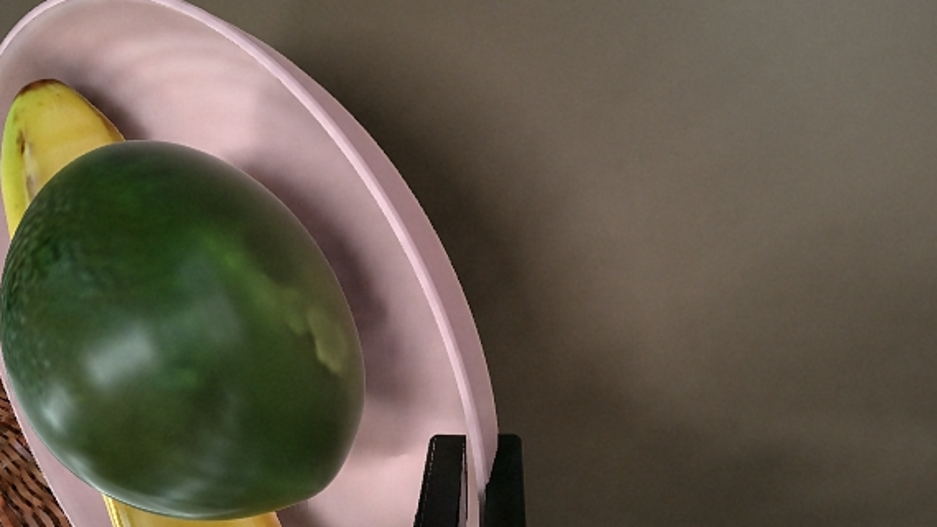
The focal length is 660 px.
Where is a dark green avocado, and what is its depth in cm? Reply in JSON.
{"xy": [140, 265], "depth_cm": 11.5}
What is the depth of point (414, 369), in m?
0.162
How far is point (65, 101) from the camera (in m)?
0.176
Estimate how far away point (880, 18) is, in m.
0.127
